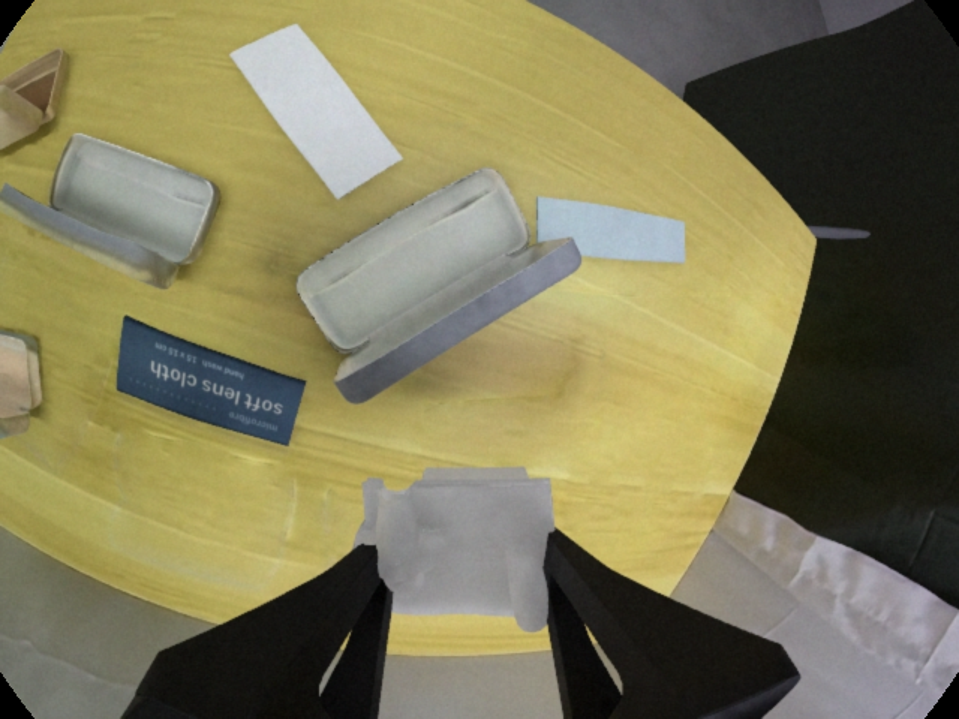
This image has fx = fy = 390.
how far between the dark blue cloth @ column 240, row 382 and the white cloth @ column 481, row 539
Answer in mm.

231 millimeters.

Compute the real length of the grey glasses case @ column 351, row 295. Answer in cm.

16.1 centimeters.

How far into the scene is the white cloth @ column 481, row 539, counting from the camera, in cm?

9.6 centimeters.

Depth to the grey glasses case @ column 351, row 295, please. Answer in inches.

10.1 inches.

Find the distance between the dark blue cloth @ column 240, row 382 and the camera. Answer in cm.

24.7 centimeters.

